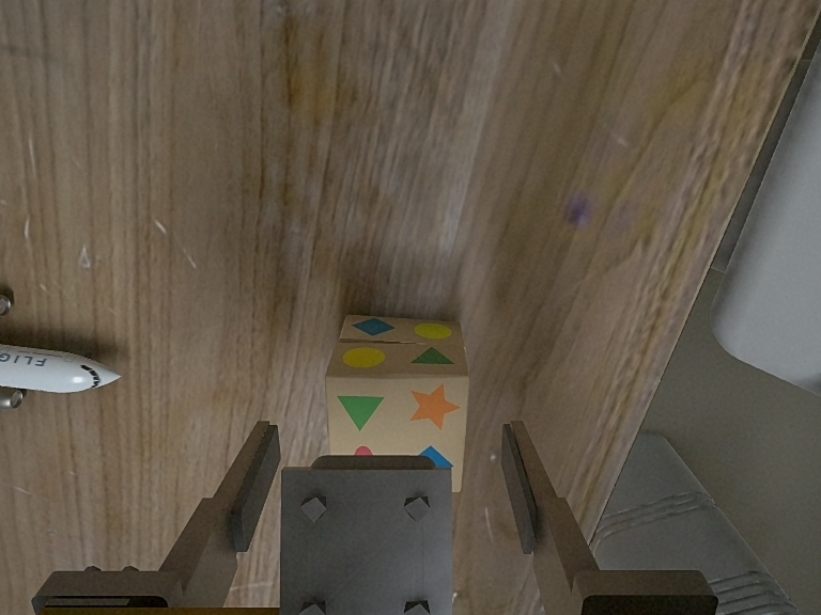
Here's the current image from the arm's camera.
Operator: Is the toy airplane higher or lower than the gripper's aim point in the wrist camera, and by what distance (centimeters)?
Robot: Up by 0.8cm.
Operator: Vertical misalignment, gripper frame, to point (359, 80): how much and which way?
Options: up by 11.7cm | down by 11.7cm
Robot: up by 11.7cm
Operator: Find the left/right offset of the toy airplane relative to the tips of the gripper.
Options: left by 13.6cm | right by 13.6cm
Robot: left by 13.6cm
